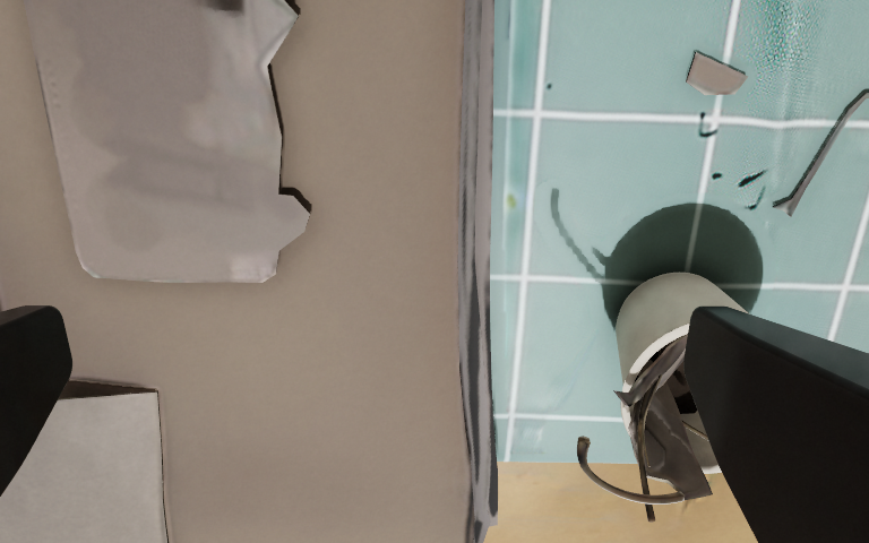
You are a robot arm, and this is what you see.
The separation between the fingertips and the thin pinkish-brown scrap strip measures 175 mm.
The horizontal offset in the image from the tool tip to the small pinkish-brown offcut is 91 mm to the right.
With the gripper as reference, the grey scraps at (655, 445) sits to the right.
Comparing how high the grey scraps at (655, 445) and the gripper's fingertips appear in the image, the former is lower.
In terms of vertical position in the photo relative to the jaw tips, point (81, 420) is further down.
